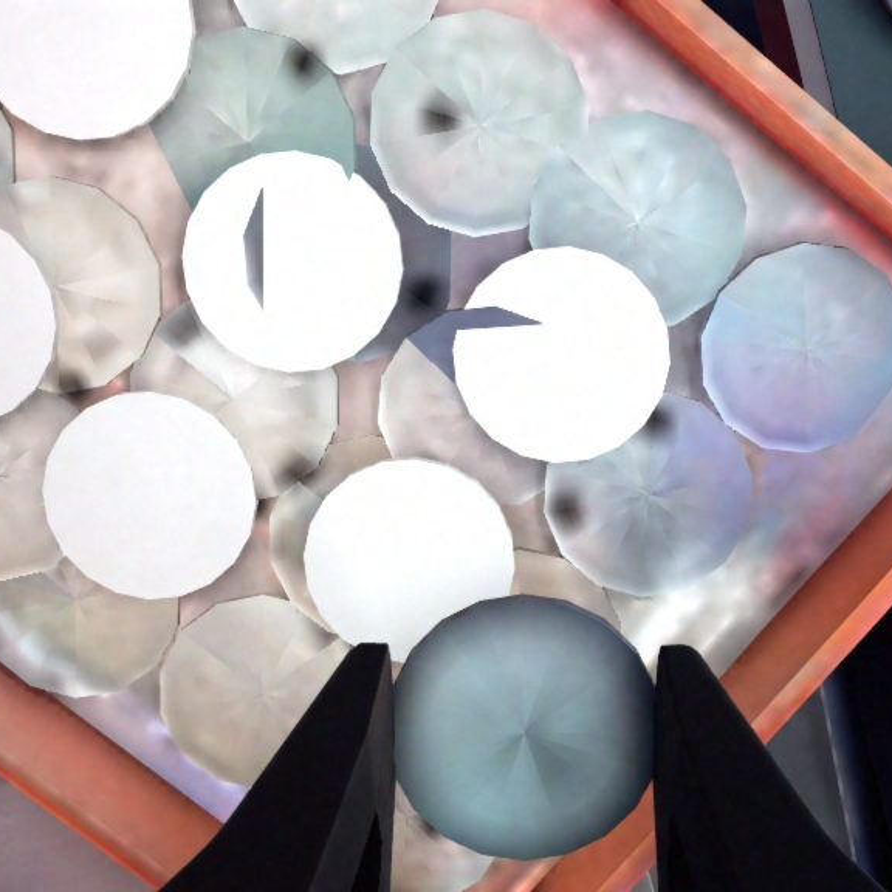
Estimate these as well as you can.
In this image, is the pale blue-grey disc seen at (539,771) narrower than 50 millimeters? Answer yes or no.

Yes.

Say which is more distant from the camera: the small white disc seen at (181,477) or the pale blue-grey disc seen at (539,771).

The small white disc, I'd say.

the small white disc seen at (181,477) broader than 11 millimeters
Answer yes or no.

Yes.

